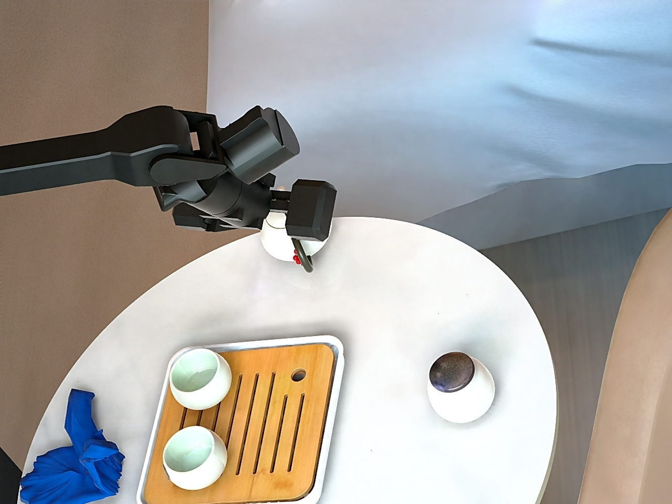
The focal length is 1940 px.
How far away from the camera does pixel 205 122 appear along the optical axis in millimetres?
1967

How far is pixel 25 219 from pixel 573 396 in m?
1.152

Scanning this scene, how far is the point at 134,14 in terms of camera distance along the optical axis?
12.328 feet

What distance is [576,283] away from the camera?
2976 millimetres

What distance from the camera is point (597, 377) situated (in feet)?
9.365

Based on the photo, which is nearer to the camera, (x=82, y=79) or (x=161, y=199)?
(x=161, y=199)

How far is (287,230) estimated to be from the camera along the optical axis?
6.691ft

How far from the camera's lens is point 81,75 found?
3.700m

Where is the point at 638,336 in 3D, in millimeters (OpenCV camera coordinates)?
(294, 82, 1886)

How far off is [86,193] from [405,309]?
1520 mm

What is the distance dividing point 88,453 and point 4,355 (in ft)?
4.377

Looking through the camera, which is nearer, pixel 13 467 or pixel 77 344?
pixel 13 467

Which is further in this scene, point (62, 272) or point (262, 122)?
point (62, 272)

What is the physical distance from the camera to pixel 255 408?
2028mm

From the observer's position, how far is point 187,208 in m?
2.100

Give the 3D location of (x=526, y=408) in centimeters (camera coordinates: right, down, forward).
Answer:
(19.1, 15.7, 193.8)

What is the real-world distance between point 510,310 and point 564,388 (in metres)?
0.866
